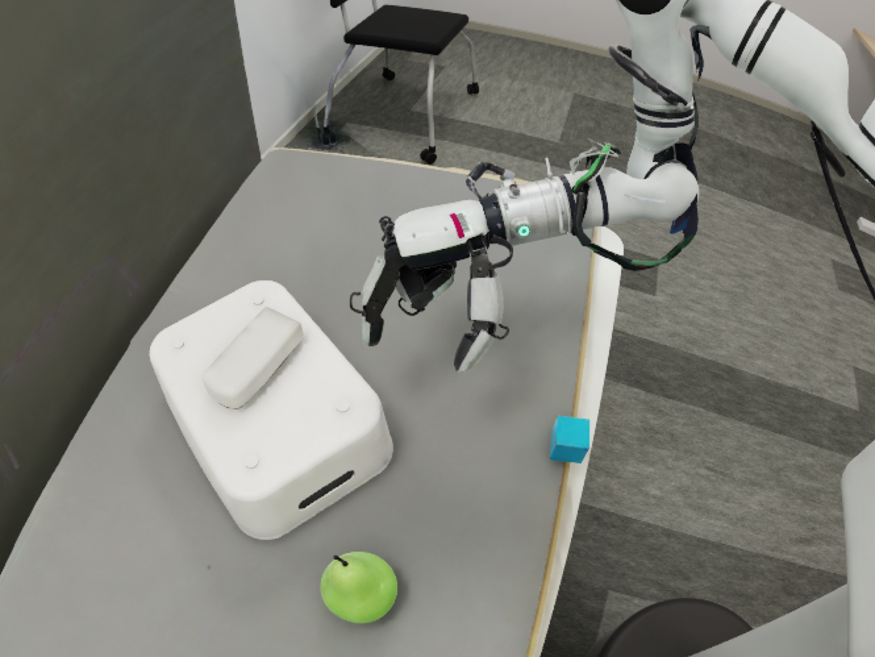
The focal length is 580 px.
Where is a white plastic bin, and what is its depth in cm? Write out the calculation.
Pixel: (259, 441)
Edge pixels: (193, 452), (343, 355)
Size in pixels = √((343 - 193)² + (452 - 355)²) = 179 px
Real size ≈ 19.0 cm
Distance = focal length × real size / size in pixels = 580 × 19.0 / 179 = 61.6 cm
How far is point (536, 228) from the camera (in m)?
0.530
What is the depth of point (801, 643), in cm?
60.4
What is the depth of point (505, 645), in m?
0.529
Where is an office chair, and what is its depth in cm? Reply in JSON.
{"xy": [412, 38], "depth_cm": 205.9}
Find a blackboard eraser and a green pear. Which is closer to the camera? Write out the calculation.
Blackboard eraser: pixel (248, 356), depth ≈ 58.4 cm
Green pear: pixel (369, 587), depth ≈ 50.1 cm
Comparison: 50.1 < 58.4
Closer: green pear
